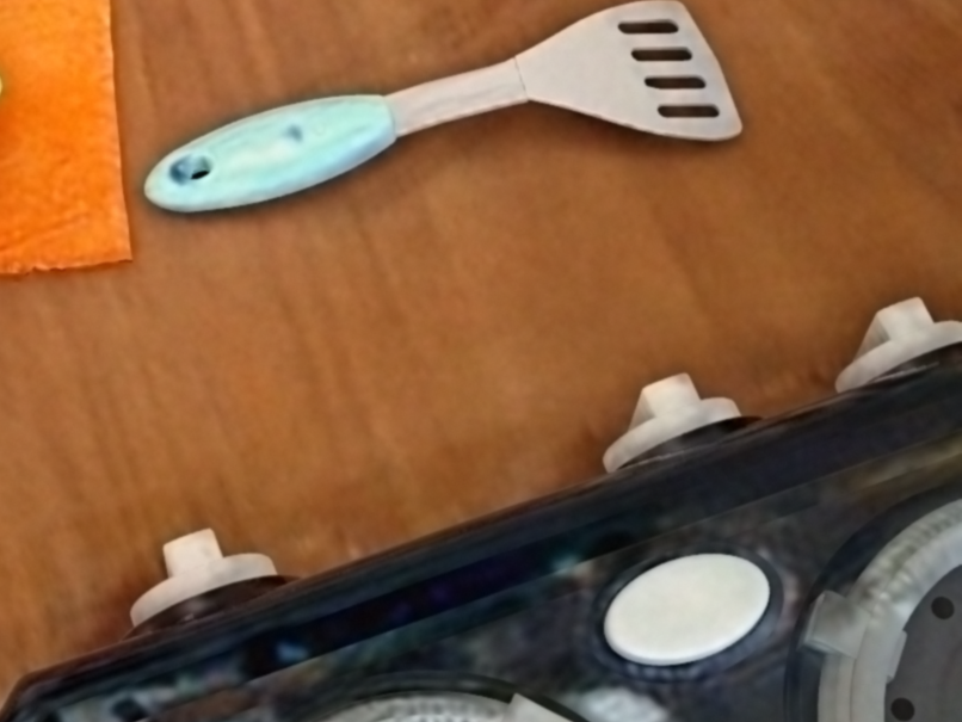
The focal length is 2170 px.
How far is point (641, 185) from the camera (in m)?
0.463
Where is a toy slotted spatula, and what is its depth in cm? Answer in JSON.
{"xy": [312, 129], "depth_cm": 45.2}
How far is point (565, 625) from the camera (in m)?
0.377
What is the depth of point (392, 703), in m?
0.363
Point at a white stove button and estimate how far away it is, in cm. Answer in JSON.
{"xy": [711, 609], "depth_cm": 37.5}
